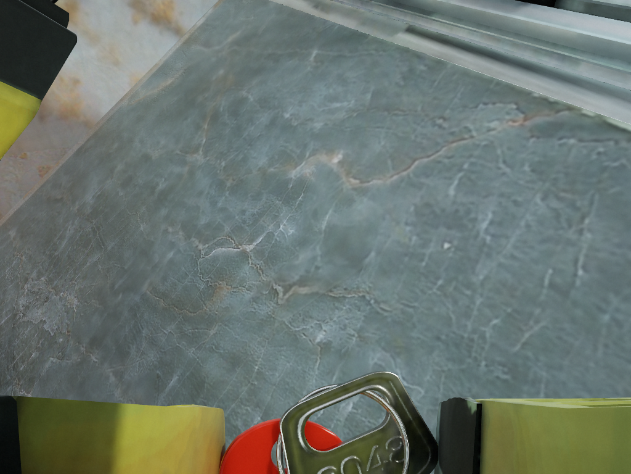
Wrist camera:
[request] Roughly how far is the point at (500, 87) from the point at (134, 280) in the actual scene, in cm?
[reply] 23.7 centimetres
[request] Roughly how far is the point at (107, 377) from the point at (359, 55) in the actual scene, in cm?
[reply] 23.7 centimetres
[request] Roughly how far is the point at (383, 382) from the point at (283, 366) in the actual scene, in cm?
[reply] 14.8 centimetres
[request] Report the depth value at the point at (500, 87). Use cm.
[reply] 25.5 centimetres
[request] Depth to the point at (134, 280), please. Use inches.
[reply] 13.6 inches
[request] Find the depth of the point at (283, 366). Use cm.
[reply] 23.5 centimetres
